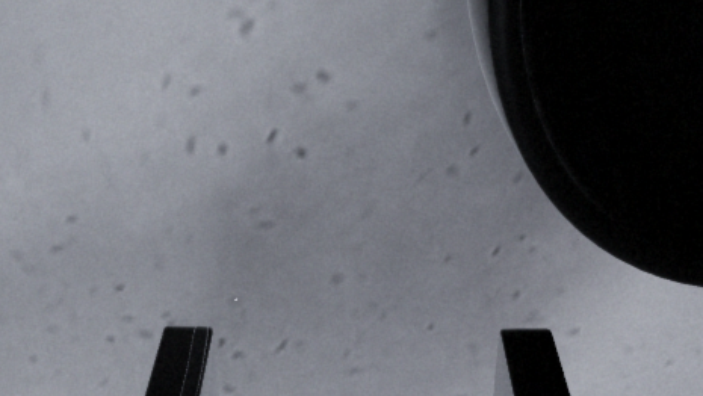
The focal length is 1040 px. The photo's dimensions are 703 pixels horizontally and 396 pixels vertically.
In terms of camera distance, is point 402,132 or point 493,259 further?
point 493,259

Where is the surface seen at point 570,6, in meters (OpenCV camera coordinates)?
(0.041, -0.036, 0.194)

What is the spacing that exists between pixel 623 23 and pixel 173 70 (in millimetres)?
88

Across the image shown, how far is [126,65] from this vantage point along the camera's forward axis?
0.193 m

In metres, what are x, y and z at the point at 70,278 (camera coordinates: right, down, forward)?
(-0.057, 0.016, 0.210)

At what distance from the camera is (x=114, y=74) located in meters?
0.193

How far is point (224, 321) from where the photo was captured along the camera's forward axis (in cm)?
22.5

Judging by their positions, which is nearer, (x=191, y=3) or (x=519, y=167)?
(x=191, y=3)

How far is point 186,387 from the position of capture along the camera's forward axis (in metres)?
0.131

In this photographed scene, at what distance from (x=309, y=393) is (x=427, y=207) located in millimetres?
53

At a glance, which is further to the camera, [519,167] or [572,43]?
[519,167]

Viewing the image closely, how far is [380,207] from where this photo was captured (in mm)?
223

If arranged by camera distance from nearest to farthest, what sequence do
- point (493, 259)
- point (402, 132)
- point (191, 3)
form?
point (191, 3), point (402, 132), point (493, 259)

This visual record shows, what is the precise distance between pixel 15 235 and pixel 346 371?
0.082 metres

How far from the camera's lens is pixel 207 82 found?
0.199 metres

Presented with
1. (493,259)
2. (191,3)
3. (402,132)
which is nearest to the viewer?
(191,3)

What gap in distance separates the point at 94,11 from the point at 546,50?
0.268 ft

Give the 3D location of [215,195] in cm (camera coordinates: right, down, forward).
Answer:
(-2.8, 0.0, 21.1)

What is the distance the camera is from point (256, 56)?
0.199m

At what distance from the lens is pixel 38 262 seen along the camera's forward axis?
20.6 cm

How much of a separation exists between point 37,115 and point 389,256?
82 millimetres

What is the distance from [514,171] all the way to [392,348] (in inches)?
1.99

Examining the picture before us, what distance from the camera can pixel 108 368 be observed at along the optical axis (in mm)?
223
